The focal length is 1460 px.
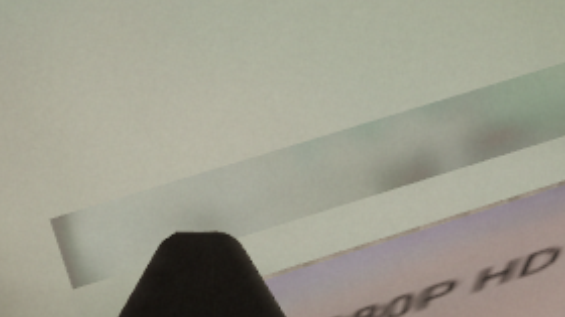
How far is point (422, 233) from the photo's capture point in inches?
6.72

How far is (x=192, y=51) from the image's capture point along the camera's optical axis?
181 mm

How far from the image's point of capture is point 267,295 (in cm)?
8.1

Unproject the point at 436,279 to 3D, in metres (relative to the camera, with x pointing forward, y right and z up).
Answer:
(0.186, 0.020, -0.015)

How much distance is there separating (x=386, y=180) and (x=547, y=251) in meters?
0.03

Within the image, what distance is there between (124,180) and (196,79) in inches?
0.65

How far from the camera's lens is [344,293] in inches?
7.02

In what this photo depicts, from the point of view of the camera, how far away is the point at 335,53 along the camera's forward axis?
0.597 feet

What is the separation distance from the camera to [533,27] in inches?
7.29

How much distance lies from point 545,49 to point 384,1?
0.069 ft

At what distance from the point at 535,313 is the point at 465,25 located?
0.164 feet

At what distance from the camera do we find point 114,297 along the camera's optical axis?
0.17 metres

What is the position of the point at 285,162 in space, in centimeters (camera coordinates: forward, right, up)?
(17.4, 0.0, 0.0)

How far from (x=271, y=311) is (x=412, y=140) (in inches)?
3.94

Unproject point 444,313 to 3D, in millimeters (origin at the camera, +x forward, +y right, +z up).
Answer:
(198, 22, -21)

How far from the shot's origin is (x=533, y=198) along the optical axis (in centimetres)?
17.4

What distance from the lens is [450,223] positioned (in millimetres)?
171
